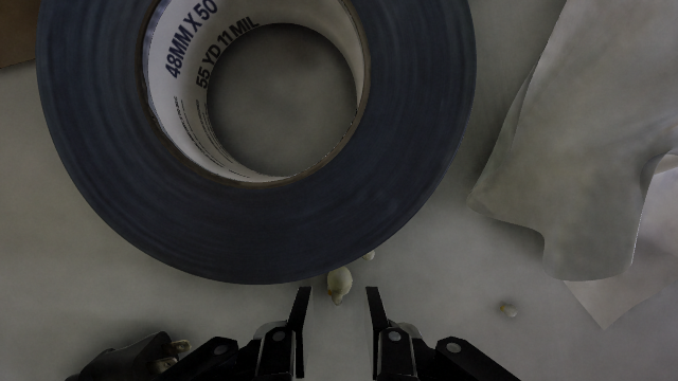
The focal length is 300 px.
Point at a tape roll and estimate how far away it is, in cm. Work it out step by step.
Pixel: (137, 167)
Edge pixels: (52, 142), (461, 142)
Span in pixels = 461 - 52 = 409 px
Physical span ≈ 14.4 cm
Depth = focal length · physical span / span in pixels = 300 · 14.4 / 409 = 10.6 cm
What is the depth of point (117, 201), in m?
0.107
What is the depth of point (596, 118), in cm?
14.5
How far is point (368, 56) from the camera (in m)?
0.101
